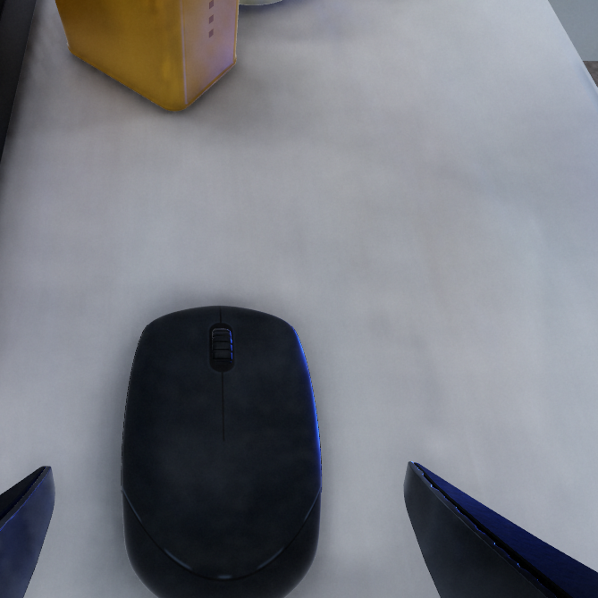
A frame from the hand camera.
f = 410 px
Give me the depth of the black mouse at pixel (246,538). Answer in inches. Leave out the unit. 3.8
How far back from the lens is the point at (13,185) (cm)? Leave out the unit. 16.7
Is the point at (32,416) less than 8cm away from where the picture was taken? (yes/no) No.
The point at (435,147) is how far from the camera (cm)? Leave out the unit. 23.0
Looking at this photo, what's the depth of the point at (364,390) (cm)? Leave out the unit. 16.0
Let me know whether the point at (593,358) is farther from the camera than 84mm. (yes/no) Yes.
